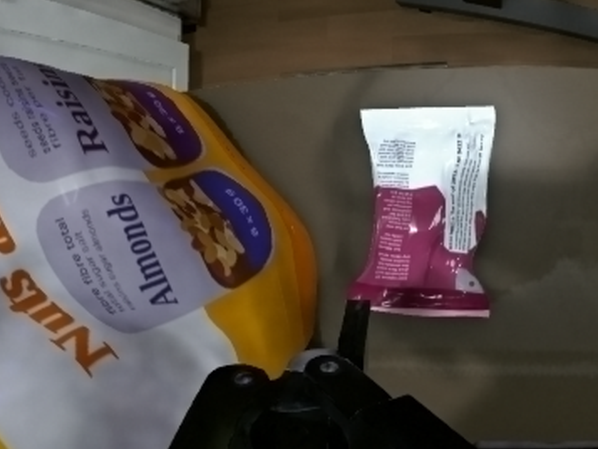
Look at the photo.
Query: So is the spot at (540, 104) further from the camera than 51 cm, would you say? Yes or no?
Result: No
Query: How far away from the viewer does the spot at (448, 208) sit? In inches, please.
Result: Roughly 11.0 in
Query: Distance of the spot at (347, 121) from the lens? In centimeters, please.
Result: Roughly 31.9 cm
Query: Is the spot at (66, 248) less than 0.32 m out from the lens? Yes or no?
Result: Yes
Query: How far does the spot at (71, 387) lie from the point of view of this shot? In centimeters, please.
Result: Roughly 14.9 cm
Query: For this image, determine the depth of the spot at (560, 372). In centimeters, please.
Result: Roughly 28.7 cm
